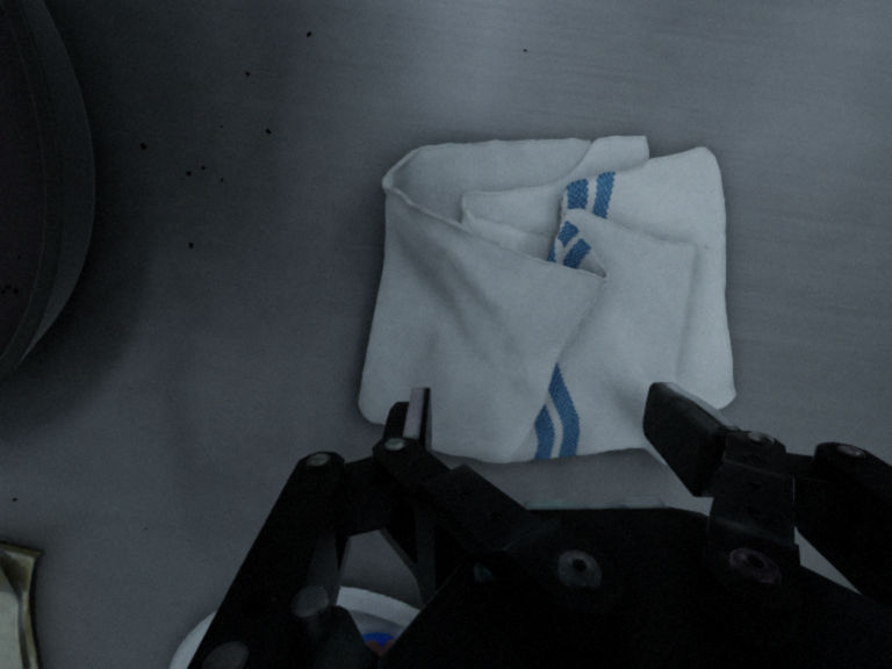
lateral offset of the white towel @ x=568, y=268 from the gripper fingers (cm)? 2.1 right
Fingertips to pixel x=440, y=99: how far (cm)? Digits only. 15.4
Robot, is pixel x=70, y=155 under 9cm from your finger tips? no
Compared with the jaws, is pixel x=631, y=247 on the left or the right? right
